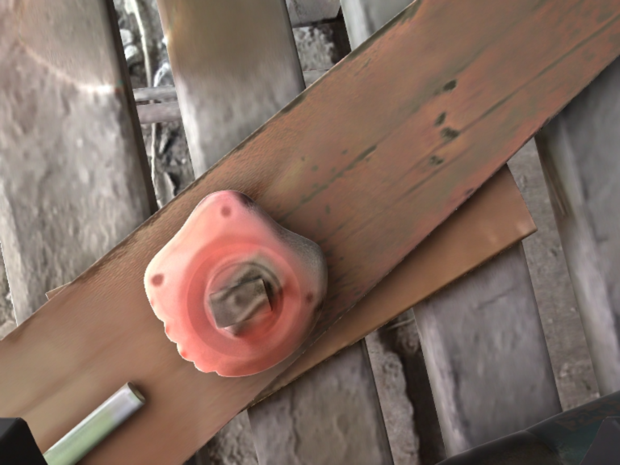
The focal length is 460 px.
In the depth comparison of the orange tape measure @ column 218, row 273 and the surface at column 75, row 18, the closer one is the orange tape measure @ column 218, row 273.
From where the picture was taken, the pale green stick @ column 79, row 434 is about 8 inches away.
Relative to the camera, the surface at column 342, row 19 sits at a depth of 48 inches.
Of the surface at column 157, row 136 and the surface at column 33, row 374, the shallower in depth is the surface at column 33, row 374.
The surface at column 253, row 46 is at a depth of 10 inches.
